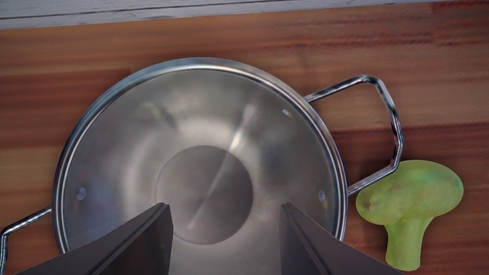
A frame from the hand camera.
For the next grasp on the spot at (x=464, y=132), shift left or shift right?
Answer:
right
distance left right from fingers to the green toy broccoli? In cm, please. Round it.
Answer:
7cm to the right
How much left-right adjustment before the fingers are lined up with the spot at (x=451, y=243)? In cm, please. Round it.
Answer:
8cm to the right
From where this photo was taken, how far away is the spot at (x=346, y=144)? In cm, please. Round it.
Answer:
19cm
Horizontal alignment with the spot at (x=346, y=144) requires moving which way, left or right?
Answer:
right
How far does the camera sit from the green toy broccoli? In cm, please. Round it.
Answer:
17cm
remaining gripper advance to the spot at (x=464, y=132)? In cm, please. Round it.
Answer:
6cm
